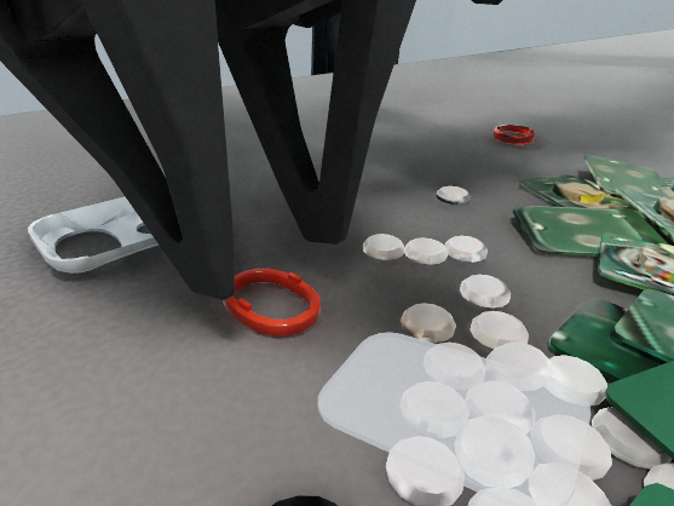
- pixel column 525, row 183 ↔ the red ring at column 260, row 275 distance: 13 centimetres
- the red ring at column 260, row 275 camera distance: 13 centimetres
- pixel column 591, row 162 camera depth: 22 centimetres
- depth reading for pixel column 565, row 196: 20 centimetres
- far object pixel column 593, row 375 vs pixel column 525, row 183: Pixel column 525, row 183
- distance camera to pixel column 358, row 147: 11 centimetres
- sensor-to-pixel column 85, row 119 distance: 9 centimetres
